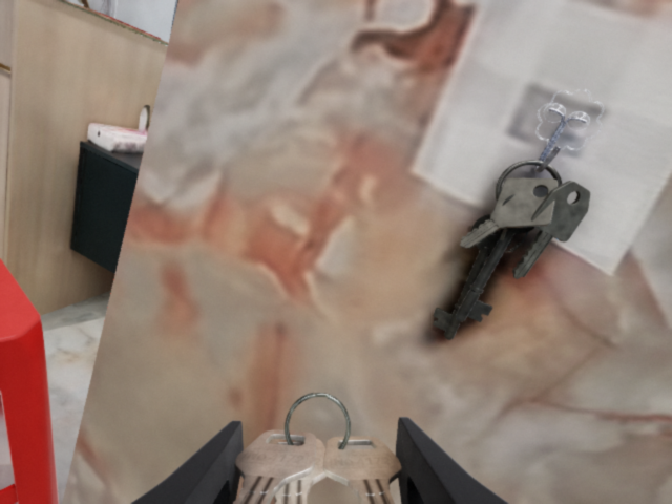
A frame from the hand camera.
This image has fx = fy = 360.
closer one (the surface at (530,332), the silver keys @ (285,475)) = the silver keys @ (285,475)
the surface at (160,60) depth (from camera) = 115.1 cm
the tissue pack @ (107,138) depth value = 101.3 cm
